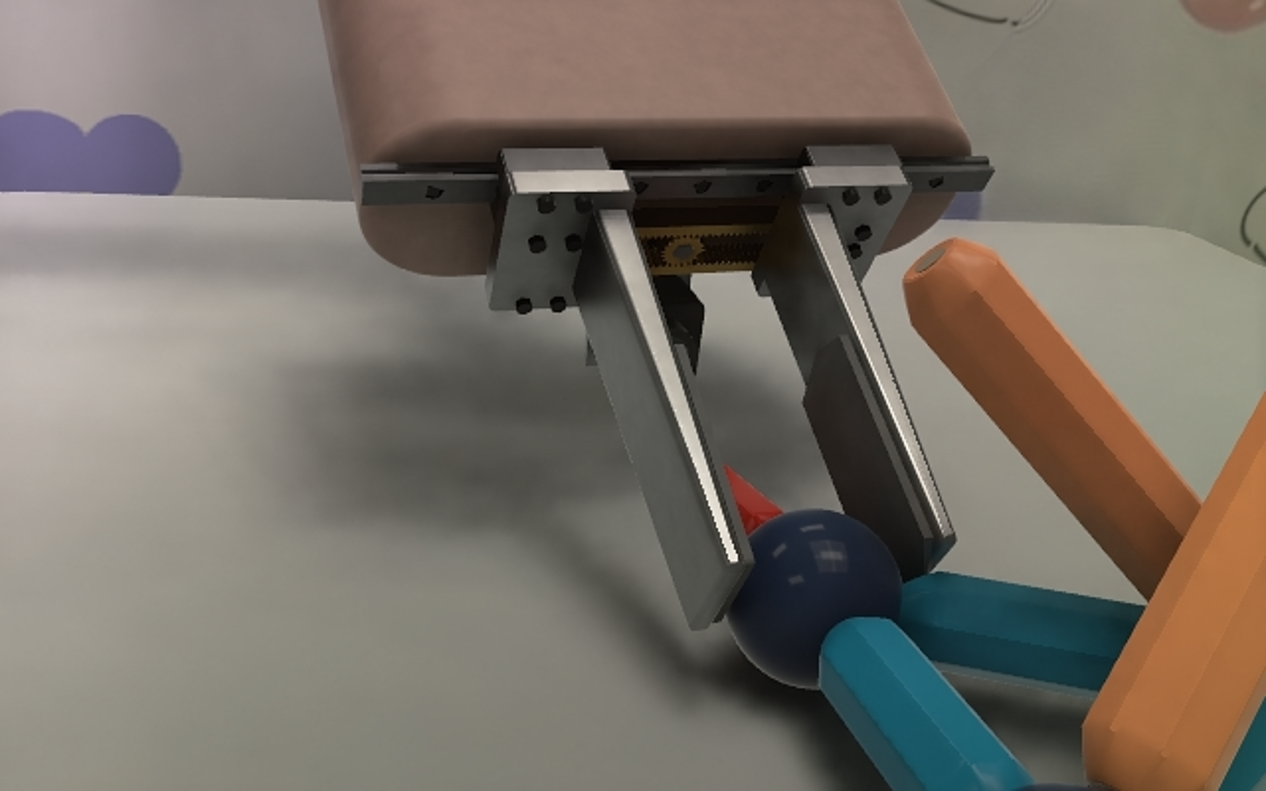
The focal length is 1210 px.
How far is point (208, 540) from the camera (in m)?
0.27
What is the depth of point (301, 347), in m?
0.39
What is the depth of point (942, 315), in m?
0.19
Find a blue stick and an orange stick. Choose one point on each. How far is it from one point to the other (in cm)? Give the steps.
Blue stick: pixel (883, 693), depth ≈ 19.3 cm
Orange stick: pixel (1126, 503), depth ≈ 19.7 cm
Gap in the image plane ≈ 5.0 cm
Depth gap = 19.7 - 19.3 = 0.4 cm
Distance = √(gap in the image plane² + depth gap²) = √(5.0² + 0.4²) = 5.0 cm
